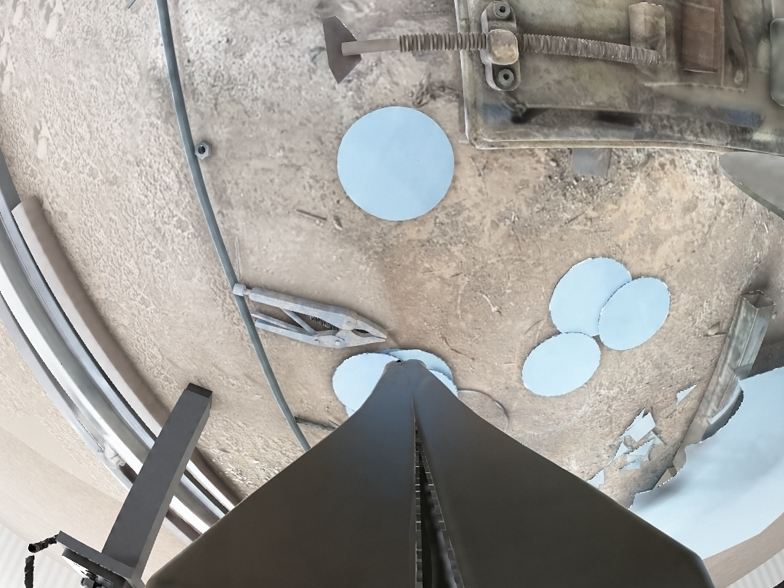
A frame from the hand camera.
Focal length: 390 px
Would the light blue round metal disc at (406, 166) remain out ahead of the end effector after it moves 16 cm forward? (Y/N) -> Y.
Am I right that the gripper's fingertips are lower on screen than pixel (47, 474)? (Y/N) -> N.
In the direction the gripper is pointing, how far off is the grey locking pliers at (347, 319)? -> About 32.9 cm.
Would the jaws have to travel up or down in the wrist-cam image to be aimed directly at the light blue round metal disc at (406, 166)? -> Up.
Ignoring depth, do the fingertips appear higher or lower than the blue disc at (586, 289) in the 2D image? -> Lower.
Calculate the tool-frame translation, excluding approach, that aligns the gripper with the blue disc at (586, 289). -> 23.5 cm to the right and 12.0 cm down.
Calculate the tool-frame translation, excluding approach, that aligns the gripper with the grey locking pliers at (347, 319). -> 5.5 cm to the left and 15.8 cm down.
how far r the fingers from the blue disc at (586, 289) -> About 42.2 cm.
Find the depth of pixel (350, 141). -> About 36.6 cm.
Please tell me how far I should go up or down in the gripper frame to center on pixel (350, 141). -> 4.3 cm up.
